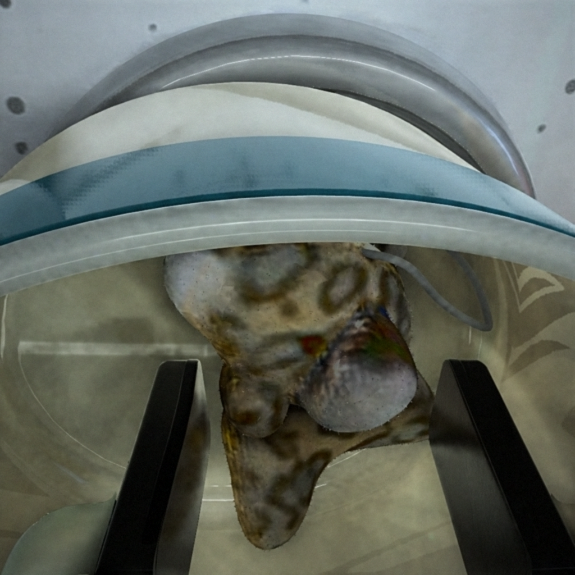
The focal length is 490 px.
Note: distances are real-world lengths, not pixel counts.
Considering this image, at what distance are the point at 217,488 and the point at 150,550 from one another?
3.34 inches

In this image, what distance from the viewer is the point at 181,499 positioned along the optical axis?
7.0cm

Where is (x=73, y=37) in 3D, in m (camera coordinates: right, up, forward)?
(-0.040, 0.047, 0.092)

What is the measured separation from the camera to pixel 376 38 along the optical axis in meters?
0.09

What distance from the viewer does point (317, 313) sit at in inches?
2.96

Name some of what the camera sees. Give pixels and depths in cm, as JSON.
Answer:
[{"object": "leopard print plush toy", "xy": [296, 395], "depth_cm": 8.3}]

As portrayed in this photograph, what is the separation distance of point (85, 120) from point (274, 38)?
3.8cm

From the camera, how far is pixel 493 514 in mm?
66

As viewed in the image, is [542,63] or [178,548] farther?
[542,63]

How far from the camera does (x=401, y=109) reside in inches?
3.78

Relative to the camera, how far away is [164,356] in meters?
0.11

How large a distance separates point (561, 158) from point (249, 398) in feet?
0.32

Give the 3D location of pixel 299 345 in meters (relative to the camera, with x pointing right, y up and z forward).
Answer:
(0.002, -0.009, 0.076)

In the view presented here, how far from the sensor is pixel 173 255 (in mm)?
72

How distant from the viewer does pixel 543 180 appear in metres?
0.12

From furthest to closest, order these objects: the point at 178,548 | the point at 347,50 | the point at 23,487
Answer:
the point at 23,487 → the point at 347,50 → the point at 178,548

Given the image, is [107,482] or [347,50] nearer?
[347,50]

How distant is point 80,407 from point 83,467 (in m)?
0.02
